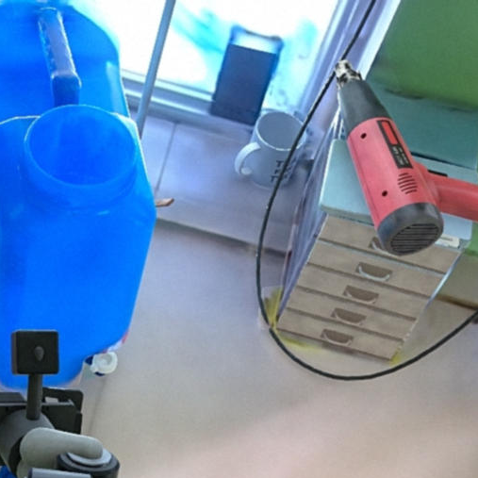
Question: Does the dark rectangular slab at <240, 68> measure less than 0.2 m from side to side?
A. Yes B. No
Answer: A. Yes

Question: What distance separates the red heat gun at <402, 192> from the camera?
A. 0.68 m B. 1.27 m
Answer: B. 1.27 m

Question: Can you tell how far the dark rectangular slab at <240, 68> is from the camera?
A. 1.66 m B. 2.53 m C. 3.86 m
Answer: A. 1.66 m

